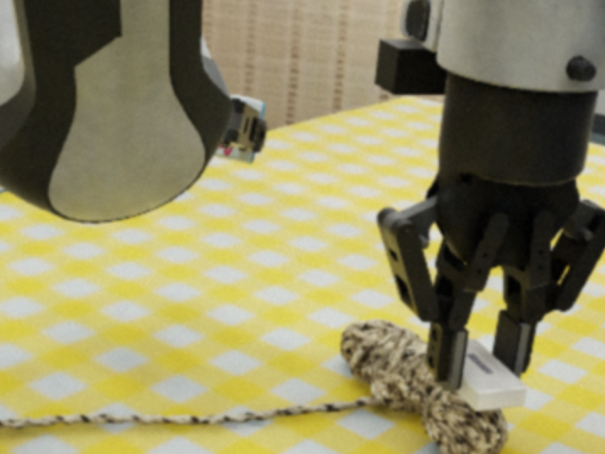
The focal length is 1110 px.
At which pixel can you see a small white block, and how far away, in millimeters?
(485, 388), 582 millimeters

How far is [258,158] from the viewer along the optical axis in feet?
3.998

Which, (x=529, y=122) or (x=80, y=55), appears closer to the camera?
(x=80, y=55)

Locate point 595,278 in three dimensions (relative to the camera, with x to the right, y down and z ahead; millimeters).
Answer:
(255, 45, 963)

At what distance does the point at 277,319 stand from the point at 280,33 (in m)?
0.806

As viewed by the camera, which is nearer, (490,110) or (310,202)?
(490,110)

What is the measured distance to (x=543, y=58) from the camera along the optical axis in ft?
1.659

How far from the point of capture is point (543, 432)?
702 mm

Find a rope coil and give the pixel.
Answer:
(377, 339)

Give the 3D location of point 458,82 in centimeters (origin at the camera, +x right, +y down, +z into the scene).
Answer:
(7.6, -7.1, 53.9)

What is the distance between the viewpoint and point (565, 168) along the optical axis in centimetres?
53.7

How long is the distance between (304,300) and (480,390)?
0.994ft

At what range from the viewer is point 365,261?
3.137 ft

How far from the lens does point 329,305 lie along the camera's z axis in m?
0.863

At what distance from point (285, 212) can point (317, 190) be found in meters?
0.081

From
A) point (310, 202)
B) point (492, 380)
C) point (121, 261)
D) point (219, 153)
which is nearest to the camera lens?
point (492, 380)

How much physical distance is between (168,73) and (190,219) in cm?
63.3

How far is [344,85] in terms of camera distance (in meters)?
1.563

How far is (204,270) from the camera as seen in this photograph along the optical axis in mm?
909
